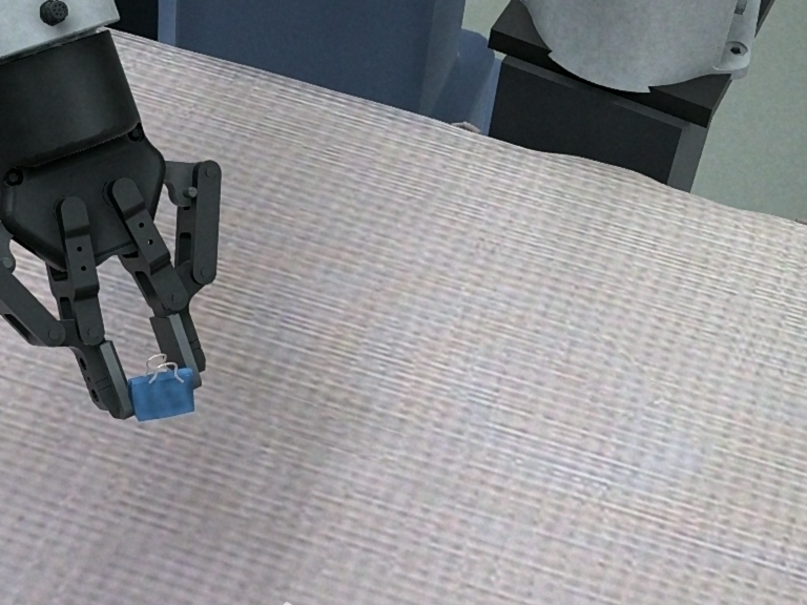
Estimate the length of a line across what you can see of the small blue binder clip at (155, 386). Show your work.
Actual size: about 3.3 cm
Edges: (127, 391), (193, 380)
Size in pixels = sqrt((193 - 127)^2 + (391 - 380)^2) = 67 px
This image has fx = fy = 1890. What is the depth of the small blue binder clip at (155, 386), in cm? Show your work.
Distance from the camera = focal length * actual size / size in pixels = 1890 * 3.3 / 67 = 93.1 cm
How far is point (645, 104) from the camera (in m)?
1.351
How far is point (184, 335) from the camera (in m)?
0.894
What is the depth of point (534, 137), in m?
1.402
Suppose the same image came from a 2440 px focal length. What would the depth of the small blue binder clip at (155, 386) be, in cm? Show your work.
Distance from the camera = focal length * actual size / size in pixels = 2440 * 3.3 / 67 = 120.2 cm
